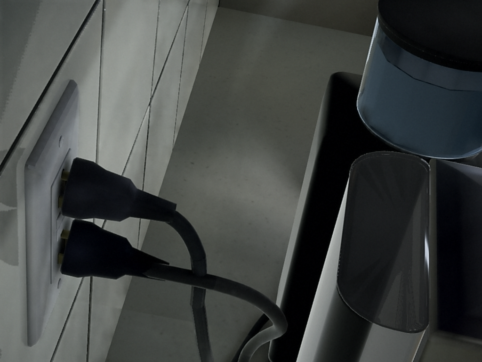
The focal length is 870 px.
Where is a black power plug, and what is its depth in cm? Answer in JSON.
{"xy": [98, 259], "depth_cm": 44.9}
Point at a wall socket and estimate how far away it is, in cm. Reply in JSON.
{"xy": [46, 186], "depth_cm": 40.4}
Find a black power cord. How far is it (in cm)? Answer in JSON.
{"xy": [173, 274], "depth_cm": 45.4}
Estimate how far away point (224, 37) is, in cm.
128.4
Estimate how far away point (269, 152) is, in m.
1.07
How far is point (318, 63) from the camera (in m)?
1.26
